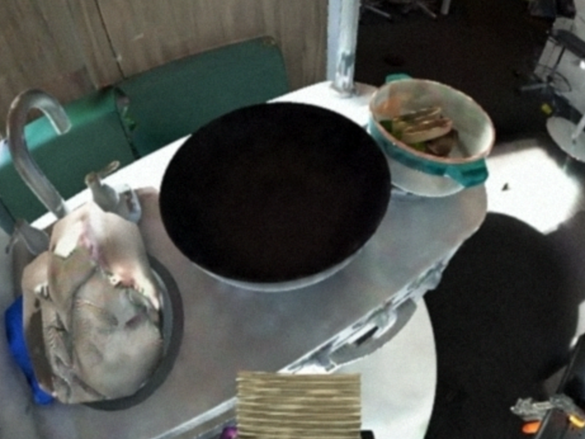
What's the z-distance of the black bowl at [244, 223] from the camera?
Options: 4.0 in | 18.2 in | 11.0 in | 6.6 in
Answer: 11.0 in
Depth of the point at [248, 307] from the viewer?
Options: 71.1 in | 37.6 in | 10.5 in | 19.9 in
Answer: 10.5 in
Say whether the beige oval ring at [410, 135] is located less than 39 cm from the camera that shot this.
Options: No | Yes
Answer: Yes
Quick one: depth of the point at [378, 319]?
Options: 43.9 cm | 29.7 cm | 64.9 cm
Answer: 29.7 cm
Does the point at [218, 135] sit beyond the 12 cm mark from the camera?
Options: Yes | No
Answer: Yes
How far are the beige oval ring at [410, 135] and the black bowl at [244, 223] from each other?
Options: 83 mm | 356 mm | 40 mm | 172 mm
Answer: 172 mm
